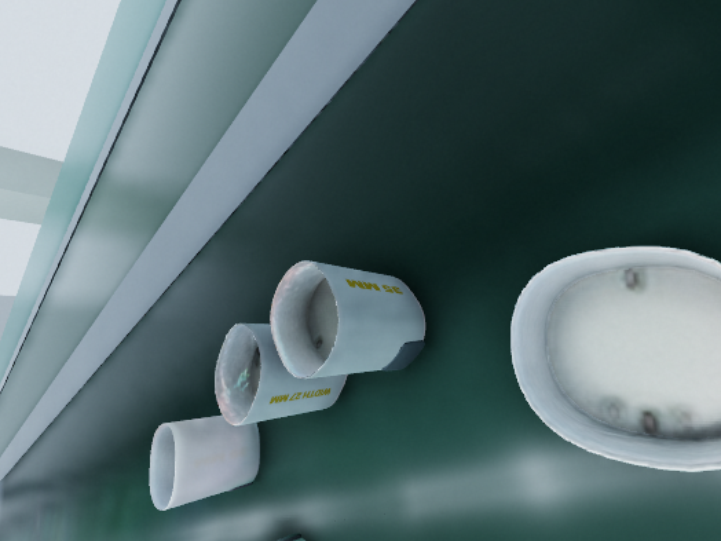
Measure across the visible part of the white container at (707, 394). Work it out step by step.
Real span ≈ 2.8 cm
Opposite edges: (652, 246), (652, 467)
Span in the image = 467 - 246 = 221 px
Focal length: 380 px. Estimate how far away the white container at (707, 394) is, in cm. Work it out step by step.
Distance from the camera = focal length * real span / span in the image = 380 * 2.8 / 221 = 4.8 cm
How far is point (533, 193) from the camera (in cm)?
9.8
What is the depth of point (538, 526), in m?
0.09
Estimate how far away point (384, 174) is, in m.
0.14
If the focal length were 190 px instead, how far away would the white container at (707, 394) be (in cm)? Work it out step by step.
Distance from the camera = focal length * real span / span in the image = 190 * 2.8 / 221 = 2.4 cm
